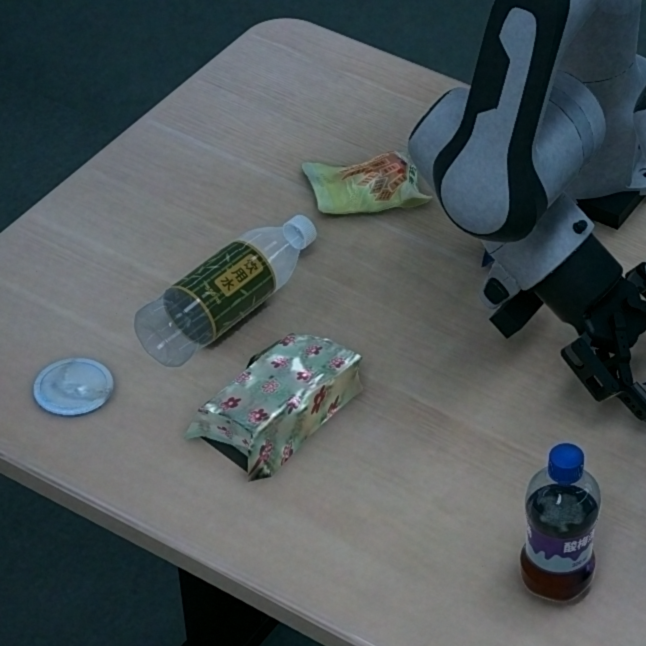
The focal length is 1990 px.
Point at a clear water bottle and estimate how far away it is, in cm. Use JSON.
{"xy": [178, 313], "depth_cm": 182.3}
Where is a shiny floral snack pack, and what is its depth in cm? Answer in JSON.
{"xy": [295, 408], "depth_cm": 178.5}
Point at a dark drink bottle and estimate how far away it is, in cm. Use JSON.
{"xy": [568, 516], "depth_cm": 159.6}
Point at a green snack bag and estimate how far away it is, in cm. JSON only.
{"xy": [332, 190], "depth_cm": 202.6}
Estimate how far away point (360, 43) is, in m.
2.231
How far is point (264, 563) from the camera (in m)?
1.699
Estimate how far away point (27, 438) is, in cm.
179.0
